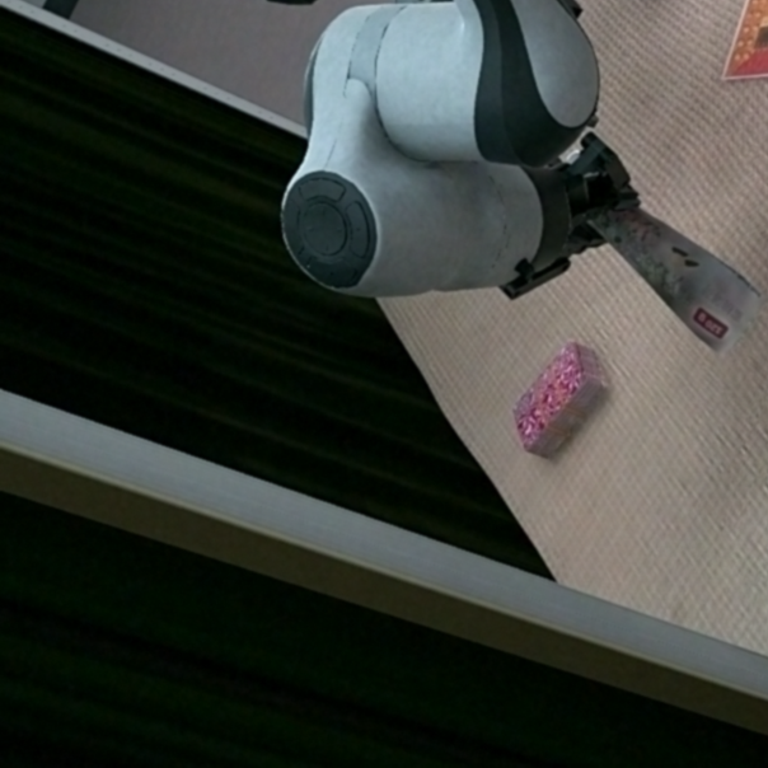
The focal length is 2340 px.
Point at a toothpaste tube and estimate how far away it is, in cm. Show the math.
Location: (672, 253)
Edges: (653, 291), (696, 244)
Apparent span = sqrt((696 - 653)^2 + (291 - 244)^2) = 64 px
Physical span: about 4.5 cm
Depth = focal length * physical span / apparent span = 2340 * 4.5 / 64 = 164.5 cm
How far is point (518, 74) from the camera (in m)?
1.341
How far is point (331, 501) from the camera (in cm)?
241.5
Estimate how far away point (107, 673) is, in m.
1.154
